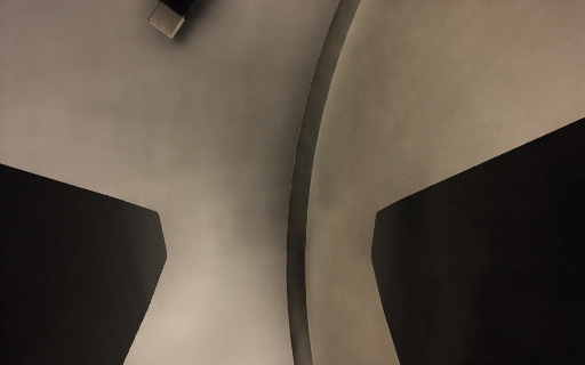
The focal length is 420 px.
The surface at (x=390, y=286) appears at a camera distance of 7 cm.
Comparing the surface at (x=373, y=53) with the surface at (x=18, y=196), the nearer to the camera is the surface at (x=18, y=196).
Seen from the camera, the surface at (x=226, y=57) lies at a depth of 11 cm.
